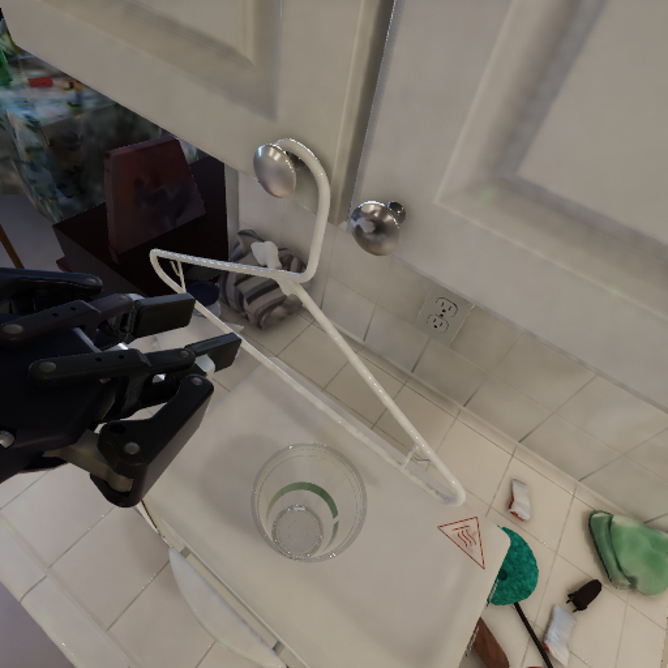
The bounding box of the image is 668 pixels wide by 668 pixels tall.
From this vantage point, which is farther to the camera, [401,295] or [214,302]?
[214,302]

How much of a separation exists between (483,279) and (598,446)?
1.857 ft

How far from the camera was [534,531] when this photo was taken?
0.668 metres

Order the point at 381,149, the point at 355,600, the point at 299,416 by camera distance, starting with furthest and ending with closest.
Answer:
the point at 299,416 > the point at 355,600 > the point at 381,149

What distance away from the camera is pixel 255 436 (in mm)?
481

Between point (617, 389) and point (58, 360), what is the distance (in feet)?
2.134

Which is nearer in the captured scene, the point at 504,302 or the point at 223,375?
the point at 504,302

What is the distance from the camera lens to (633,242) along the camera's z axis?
0.632ft

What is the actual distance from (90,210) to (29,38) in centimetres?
107.4

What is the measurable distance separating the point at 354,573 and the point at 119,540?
13.87 inches

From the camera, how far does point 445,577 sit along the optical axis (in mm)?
420

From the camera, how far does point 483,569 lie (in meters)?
0.429

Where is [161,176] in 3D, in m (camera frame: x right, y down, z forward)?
(-0.464, -0.422, 1.140)

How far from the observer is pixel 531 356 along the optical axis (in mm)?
632

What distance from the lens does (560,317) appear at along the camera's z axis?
229mm

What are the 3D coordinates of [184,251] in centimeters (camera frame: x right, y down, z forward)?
(-44.4, -24.6, 126.3)

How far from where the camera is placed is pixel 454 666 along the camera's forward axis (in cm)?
37.7
